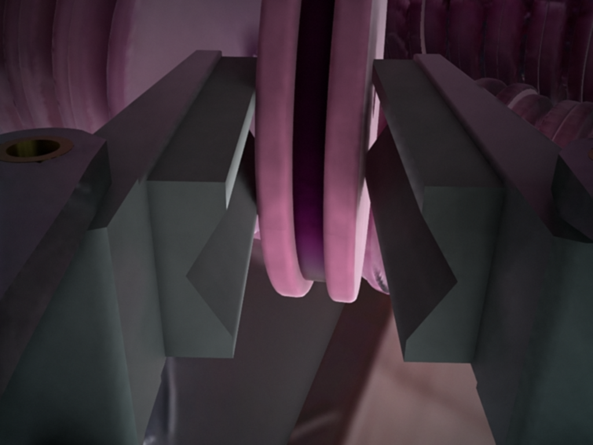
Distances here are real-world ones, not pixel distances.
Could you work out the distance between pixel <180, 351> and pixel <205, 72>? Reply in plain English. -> The Euclidean distance from pixel <180, 351> to pixel <205, 72> measures 4.5 centimeters.
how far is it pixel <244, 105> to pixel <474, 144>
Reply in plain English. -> The vector from pixel <244, 105> to pixel <474, 144> has a length of 3.0 centimeters.
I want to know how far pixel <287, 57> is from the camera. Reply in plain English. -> In this image, the depth of pixel <287, 57> is roughly 8.5 centimeters.
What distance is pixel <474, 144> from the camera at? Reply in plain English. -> The estimated depth of pixel <474, 144> from the camera is 6.7 centimeters.
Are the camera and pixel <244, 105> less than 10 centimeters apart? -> yes
